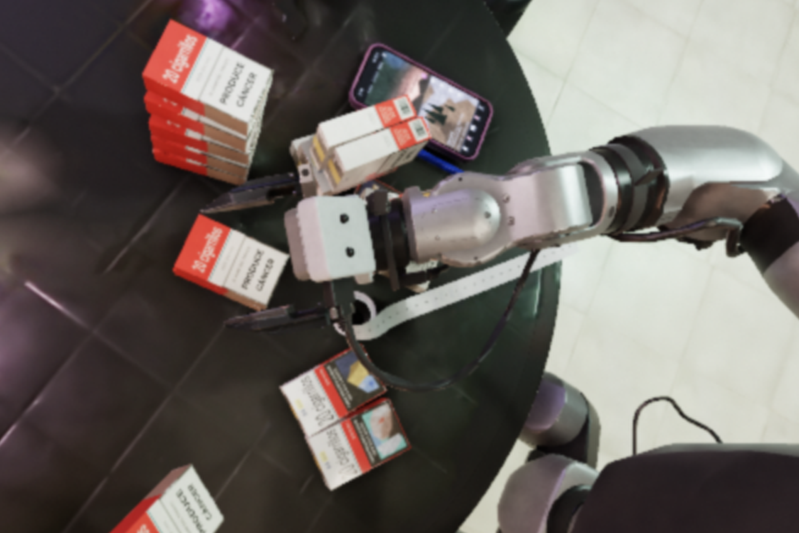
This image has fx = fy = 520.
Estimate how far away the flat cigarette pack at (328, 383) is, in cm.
51.1
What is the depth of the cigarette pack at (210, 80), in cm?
40.8
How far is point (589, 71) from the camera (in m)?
1.543
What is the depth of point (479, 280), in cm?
58.0
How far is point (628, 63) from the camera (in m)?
1.572
